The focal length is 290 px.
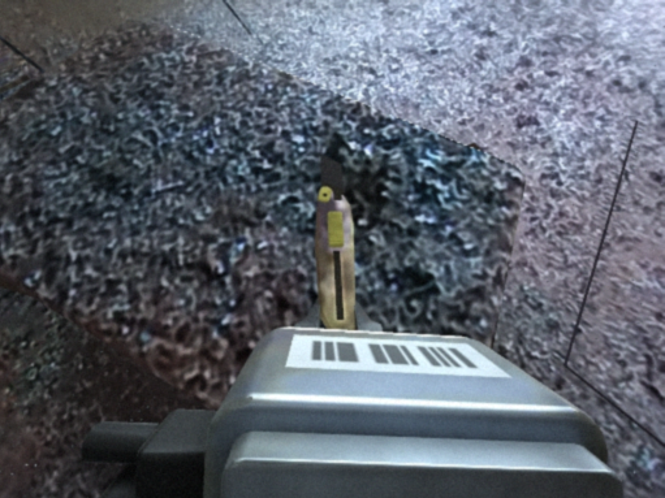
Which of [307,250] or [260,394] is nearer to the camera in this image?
[260,394]

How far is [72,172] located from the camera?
0.785 feet

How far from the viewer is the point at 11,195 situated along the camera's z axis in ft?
0.750

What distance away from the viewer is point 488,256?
8.14 inches

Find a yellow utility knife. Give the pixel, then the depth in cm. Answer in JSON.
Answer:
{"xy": [331, 229], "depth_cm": 19.0}

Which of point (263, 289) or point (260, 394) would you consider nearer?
point (260, 394)

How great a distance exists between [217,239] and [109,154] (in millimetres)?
136

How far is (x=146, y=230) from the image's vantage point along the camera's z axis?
0.706 ft

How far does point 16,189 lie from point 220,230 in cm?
17.5

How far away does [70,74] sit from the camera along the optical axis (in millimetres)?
295

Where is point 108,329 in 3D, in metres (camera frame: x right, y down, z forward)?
(-0.143, 0.051, 0.183)

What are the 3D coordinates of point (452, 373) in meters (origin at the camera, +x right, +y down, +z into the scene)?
(0.015, 0.015, 0.036)

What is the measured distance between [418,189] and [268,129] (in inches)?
5.67

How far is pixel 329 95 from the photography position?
283mm

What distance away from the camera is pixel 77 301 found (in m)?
0.191

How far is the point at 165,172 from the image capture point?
240mm

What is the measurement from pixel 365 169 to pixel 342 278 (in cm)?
10.7

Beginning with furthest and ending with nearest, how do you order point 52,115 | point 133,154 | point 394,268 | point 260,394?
point 52,115 → point 133,154 → point 394,268 → point 260,394
